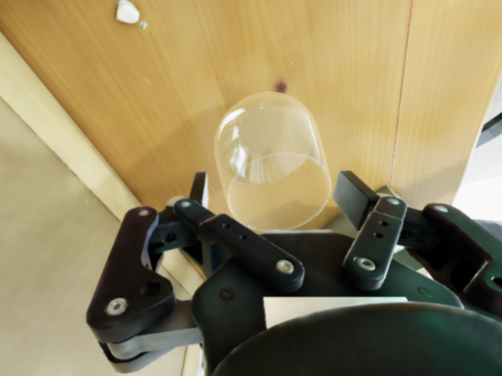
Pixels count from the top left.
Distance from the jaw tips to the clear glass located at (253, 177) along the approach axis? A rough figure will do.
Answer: 7 cm.
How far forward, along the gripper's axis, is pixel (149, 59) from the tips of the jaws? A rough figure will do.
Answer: 8 cm.
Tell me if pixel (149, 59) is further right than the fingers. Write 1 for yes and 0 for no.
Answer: 0
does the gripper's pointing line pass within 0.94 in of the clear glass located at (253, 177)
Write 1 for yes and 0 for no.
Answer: 0
